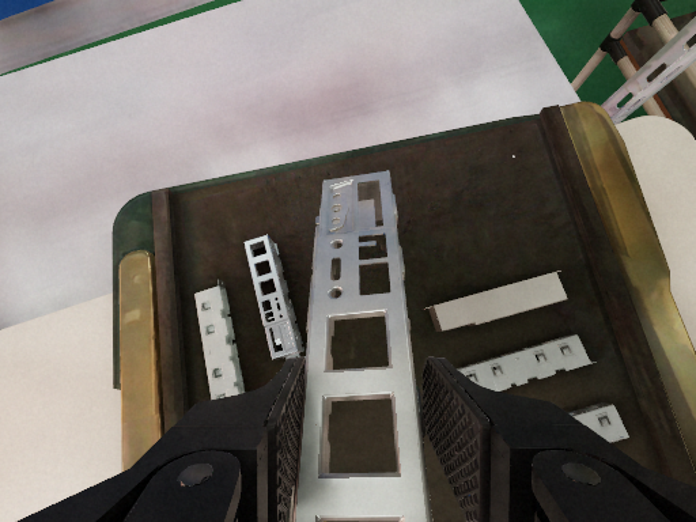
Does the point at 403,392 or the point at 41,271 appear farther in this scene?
the point at 41,271

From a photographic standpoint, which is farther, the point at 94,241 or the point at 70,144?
the point at 70,144

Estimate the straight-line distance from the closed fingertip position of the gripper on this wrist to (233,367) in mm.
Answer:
265

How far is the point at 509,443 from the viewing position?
4.6cm

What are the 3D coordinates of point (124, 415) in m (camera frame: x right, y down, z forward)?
(-0.217, 0.150, 0.320)

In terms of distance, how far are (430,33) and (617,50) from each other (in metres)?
0.684

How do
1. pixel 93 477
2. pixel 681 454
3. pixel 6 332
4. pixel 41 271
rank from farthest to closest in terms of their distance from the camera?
pixel 41 271
pixel 6 332
pixel 93 477
pixel 681 454

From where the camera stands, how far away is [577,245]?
353 millimetres

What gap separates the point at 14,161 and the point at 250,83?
402 mm

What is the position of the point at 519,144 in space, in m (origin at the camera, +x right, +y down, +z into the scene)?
(0.203, -0.137, 0.390)

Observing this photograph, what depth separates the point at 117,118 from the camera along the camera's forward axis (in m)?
0.549

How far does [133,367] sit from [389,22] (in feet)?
2.123

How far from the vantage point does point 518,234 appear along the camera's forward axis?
0.359 meters

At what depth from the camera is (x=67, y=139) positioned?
542 mm

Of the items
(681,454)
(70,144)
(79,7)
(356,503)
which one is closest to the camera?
(356,503)

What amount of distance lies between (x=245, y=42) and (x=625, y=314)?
67.3 centimetres

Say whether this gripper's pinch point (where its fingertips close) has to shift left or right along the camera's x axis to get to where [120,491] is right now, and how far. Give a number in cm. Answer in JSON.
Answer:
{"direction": "left", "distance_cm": 3.0}

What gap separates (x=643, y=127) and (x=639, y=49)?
0.672 m

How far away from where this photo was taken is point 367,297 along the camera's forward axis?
3.45 inches

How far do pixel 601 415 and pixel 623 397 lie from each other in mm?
40

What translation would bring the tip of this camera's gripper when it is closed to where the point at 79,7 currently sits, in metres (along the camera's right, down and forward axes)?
(-0.125, -0.148, 0.058)

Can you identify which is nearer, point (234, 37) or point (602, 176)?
point (602, 176)

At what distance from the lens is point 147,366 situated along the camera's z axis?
332mm

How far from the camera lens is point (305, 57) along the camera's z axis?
22.29 inches

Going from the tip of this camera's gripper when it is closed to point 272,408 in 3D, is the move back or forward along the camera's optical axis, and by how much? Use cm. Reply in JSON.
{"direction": "back", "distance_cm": 3.3}

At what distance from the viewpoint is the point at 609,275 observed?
13.03 inches

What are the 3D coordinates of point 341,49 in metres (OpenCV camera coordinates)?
(-0.011, -0.363, 0.568)
